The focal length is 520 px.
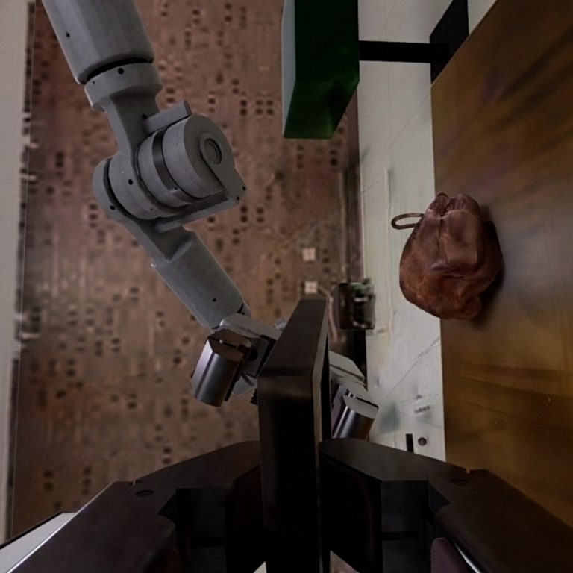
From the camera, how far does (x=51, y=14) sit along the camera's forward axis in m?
0.543

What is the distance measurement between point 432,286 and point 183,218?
34.1 centimetres

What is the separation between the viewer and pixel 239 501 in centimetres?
15.6

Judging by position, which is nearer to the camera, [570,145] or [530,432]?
[570,145]

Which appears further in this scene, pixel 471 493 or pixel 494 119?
pixel 494 119

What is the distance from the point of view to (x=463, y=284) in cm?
37.6

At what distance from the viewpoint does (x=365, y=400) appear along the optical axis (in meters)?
0.391

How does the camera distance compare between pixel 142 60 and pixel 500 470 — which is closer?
pixel 500 470

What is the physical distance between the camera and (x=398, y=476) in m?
0.157

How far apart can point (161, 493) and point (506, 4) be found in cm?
40.7

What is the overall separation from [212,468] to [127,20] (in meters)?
0.527

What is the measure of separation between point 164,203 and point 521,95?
379 mm

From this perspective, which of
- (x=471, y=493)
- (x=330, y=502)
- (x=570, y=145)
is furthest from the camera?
(x=570, y=145)

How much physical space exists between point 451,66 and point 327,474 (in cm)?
42.9

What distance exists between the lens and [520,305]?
1.190 feet

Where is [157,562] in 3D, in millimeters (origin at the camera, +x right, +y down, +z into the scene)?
(-28, 61, 113)

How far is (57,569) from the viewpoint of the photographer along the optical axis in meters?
0.107

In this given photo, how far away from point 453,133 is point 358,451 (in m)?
0.378

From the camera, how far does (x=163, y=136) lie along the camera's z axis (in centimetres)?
54.8

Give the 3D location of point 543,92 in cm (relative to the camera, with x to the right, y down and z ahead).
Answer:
(16.7, -12.6, 33.5)

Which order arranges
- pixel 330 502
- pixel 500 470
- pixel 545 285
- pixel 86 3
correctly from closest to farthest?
pixel 330 502
pixel 545 285
pixel 500 470
pixel 86 3

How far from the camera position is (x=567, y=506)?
311 mm

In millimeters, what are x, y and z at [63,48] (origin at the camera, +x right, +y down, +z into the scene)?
(-239, -255, 554)
